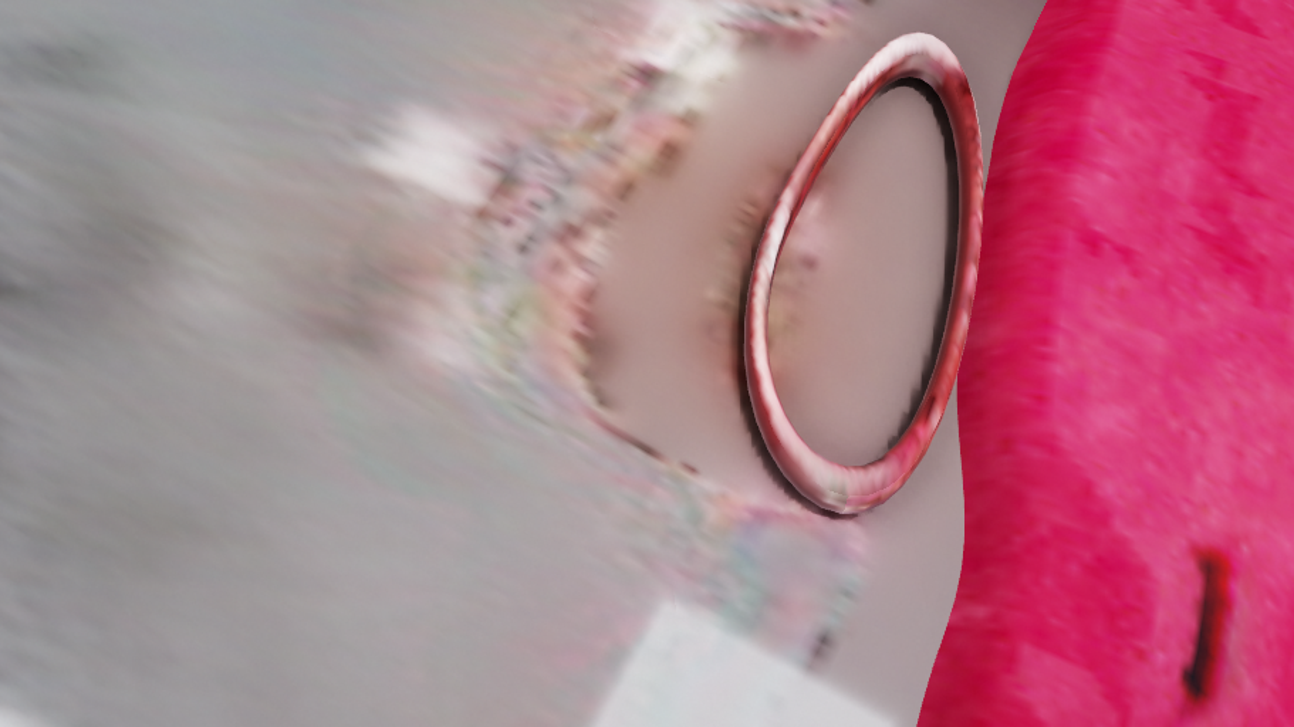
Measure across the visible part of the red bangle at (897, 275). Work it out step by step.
True size ~ 3.9 cm
Edge pixels: (757, 248), (974, 291)
Size in pixels = sqrt((974 - 757)**2 + (291 - 248)**2) = 221 px
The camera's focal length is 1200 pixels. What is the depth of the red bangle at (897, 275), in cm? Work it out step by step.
Depth = focal length * true size / size in pixels = 1200 * 3.9 / 221 = 21.2 cm
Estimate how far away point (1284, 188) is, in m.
0.217
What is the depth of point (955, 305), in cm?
21.4
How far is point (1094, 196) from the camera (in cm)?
21.7
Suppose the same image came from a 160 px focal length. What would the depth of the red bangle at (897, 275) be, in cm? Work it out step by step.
Depth = focal length * true size / size in pixels = 160 * 3.9 / 221 = 2.8 cm
